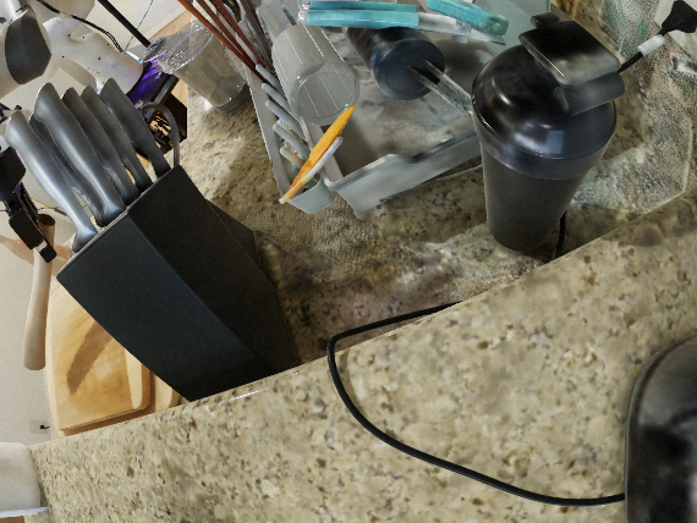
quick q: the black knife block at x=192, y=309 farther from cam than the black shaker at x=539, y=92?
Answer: Yep
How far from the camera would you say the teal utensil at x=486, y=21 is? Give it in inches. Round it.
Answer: 10 inches
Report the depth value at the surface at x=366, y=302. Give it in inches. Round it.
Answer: 15 inches
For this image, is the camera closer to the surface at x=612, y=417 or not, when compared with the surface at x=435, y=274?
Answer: Yep
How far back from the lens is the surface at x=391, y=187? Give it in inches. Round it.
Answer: 14 inches
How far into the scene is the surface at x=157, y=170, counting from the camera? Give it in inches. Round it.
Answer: 12 inches
